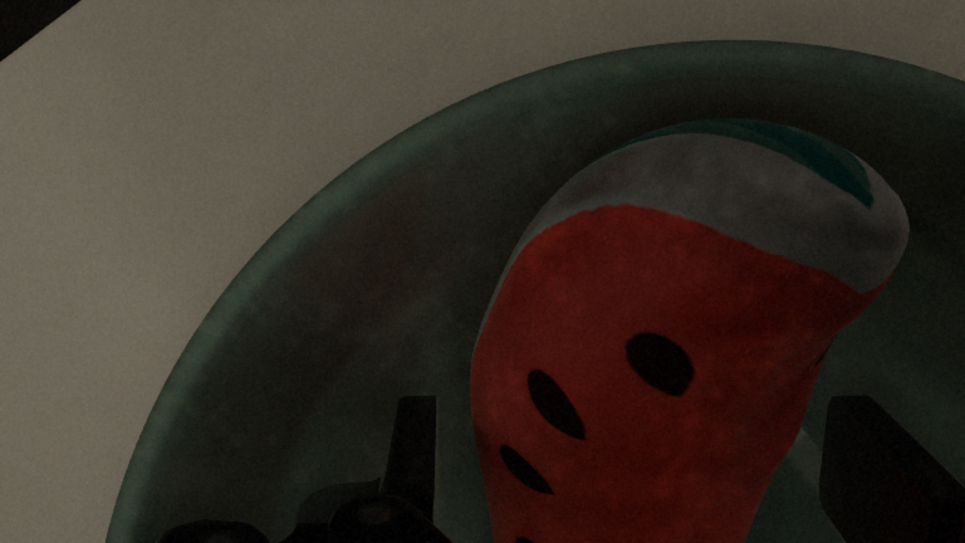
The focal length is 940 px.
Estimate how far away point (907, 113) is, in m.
0.127
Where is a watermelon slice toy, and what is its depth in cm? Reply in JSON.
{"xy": [715, 365], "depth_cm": 11.4}
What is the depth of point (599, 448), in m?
0.130
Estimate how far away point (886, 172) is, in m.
0.139
